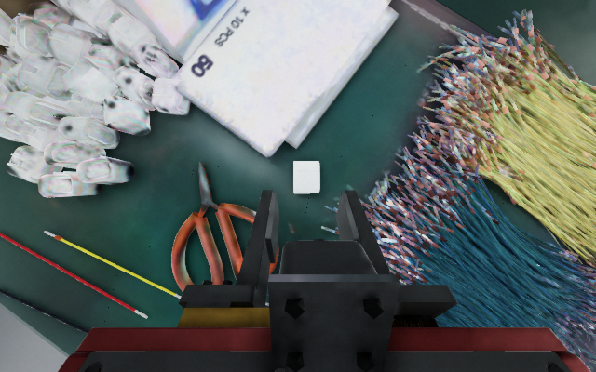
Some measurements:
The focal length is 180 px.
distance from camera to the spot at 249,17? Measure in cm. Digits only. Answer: 16.8
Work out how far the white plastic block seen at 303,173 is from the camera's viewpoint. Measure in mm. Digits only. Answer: 158
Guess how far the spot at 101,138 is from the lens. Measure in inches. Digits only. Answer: 6.5
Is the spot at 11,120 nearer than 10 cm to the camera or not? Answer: no
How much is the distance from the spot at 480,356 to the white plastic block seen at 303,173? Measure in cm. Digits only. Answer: 13.1
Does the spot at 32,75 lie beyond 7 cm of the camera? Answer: yes
